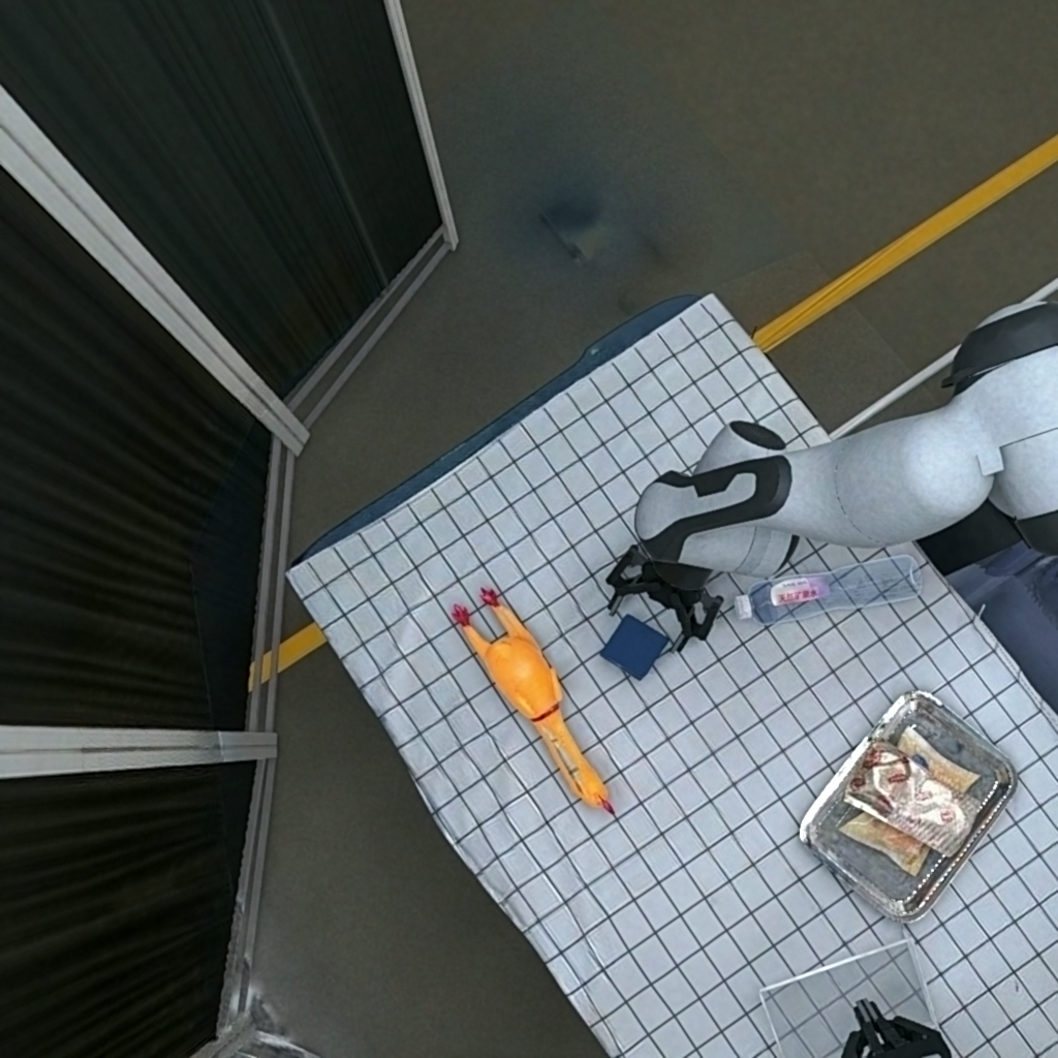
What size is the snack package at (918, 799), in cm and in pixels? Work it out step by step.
True size ≈ 15.6 cm
Endpoints: (857, 766), (971, 827)
Apparent size = sqrt((971 - 857)^2 + (827 - 766)^2) = 129 px
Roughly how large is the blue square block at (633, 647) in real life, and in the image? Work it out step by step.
True size ≈ 6.9 cm
Endpoints: (620, 669), (648, 625)
Apparent size = sqrt((648 - 620)^2 + (669 - 625)^2) = 52 px
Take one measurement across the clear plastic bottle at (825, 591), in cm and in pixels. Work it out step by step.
True size ≈ 21.9 cm
Endpoints: (751, 605), (920, 574)
Apparent size = sqrt((920 - 751)^2 + (605 - 574)^2) = 172 px
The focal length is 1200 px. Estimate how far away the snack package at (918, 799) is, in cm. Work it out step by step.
Distance = focal length * true size / apparent size = 1200 * 15.6 / 129 = 145.1 cm
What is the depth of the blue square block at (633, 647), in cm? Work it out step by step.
Distance = focal length * true size / apparent size = 1200 * 6.9 / 52 = 159.2 cm
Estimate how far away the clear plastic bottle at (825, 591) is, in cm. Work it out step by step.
Distance = focal length * true size / apparent size = 1200 * 21.9 / 172 = 152.8 cm
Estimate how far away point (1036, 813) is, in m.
1.529
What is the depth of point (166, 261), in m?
1.582
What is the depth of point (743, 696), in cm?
157.1
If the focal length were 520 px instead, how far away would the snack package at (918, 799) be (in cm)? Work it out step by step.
Distance = focal length * true size / apparent size = 520 * 15.6 / 129 = 62.9 cm
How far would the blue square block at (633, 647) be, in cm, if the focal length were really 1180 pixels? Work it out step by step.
Distance = focal length * true size / apparent size = 1180 * 6.9 / 52 = 156.6 cm
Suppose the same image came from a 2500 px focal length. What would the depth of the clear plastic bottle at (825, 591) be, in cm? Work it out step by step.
Distance = focal length * true size / apparent size = 2500 * 21.9 / 172 = 318.3 cm
